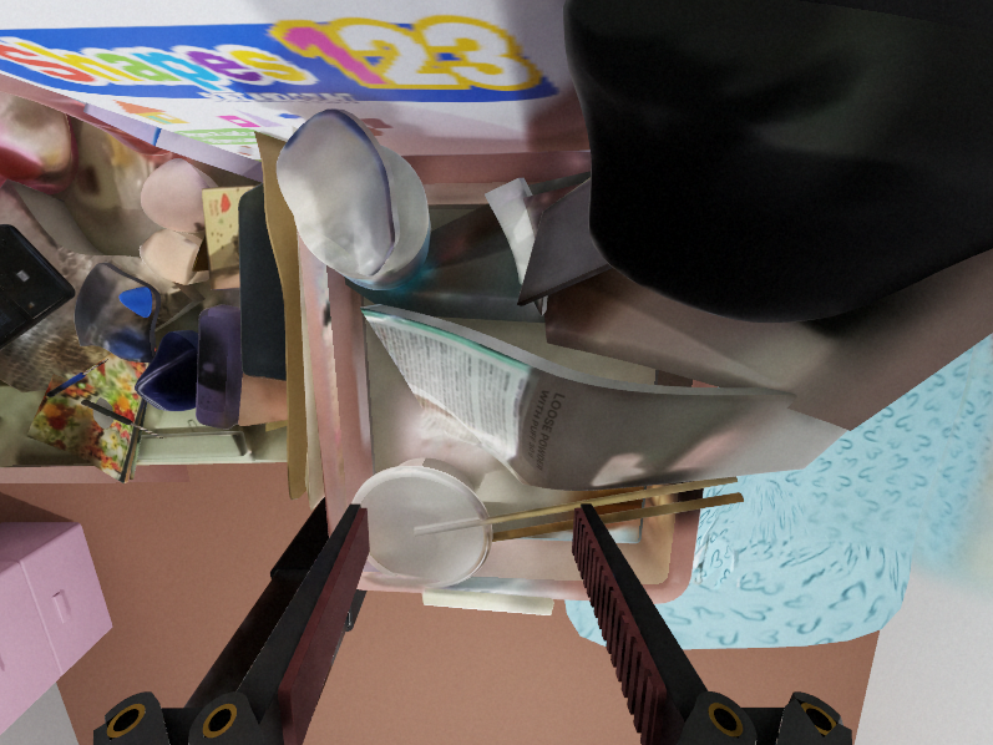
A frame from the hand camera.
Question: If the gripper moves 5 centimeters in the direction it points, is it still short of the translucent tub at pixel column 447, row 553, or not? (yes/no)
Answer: no

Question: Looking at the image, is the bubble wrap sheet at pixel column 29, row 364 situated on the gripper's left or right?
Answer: left

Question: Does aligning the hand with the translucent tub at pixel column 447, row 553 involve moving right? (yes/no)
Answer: no

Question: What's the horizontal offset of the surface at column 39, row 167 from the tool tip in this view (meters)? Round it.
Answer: 0.33 meters to the left

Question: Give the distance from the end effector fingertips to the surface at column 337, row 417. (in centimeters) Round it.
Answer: 9 centimeters

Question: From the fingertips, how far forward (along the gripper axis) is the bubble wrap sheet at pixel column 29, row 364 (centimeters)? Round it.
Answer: 18 centimeters

